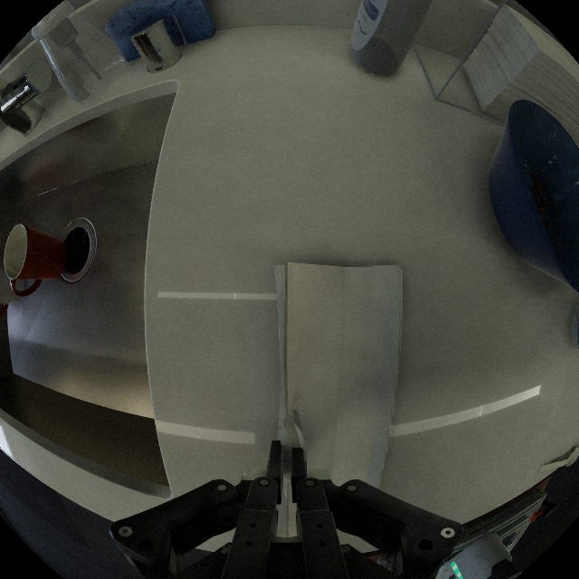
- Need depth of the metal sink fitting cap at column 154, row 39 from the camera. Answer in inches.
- 5.1 inches.
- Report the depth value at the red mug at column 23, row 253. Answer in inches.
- 10.7 inches.
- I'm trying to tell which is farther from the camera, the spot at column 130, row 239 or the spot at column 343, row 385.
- The spot at column 130, row 239.
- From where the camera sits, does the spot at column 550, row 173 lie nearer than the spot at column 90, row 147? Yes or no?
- Yes.
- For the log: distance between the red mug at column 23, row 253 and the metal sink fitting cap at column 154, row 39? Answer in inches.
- 16.5 inches.
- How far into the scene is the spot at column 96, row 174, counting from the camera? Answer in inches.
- 13.0 inches.
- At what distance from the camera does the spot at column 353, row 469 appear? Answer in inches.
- 6.2 inches.
